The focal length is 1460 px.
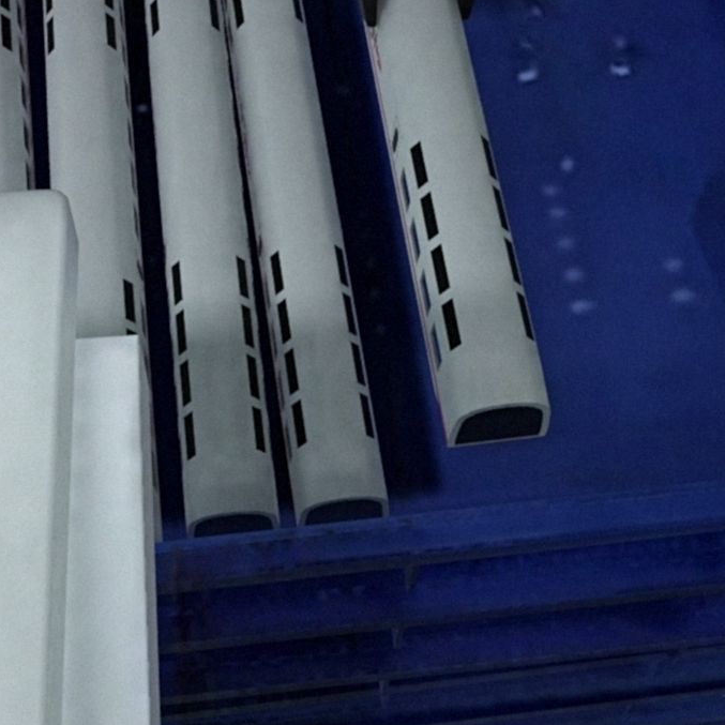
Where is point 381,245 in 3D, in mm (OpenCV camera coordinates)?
(8, -49, 615)

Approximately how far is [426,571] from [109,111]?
231 mm

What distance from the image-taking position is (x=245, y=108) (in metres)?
0.611

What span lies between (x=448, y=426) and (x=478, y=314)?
0.040m

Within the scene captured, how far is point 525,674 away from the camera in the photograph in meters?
0.669

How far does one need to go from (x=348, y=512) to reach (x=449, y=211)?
11.7 cm

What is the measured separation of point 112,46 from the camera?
618 millimetres

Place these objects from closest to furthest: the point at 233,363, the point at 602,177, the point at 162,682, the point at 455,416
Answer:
the point at 455,416
the point at 233,363
the point at 162,682
the point at 602,177

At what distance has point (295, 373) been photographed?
0.546 m

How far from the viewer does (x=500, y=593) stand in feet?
1.797

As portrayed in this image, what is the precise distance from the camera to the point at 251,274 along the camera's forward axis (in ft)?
1.913

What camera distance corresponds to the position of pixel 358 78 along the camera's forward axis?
65.6 cm

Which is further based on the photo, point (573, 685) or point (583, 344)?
point (573, 685)

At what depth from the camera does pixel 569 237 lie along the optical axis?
0.621m

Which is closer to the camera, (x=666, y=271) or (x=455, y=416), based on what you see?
(x=455, y=416)

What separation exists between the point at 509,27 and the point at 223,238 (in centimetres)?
19.2

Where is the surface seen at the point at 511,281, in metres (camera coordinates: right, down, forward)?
(0.050, -0.028, 0.495)

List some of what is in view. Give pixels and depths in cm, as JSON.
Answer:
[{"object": "white train car shell", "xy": [408, 68], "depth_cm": 53.6}]
